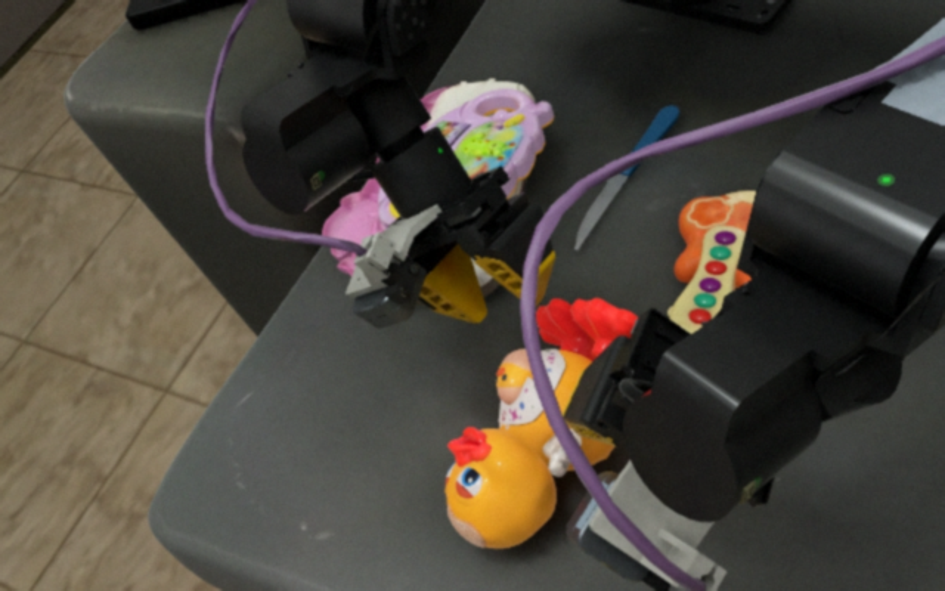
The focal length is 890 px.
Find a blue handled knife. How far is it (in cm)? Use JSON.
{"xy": [616, 183], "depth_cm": 84.8}
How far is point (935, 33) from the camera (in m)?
0.371
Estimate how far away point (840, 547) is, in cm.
60.0
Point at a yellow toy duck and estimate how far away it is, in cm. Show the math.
Position in the image: (511, 494)
Opposite edges: (497, 428), (521, 542)
Span in the image = √((521 - 497)² + (542 - 428)²) = 116 px
Real span ≈ 8.0 cm
Distance from the camera = focal length × real span / span in the image = 890 × 8.0 / 116 = 61.4 cm
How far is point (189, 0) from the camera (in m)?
0.923
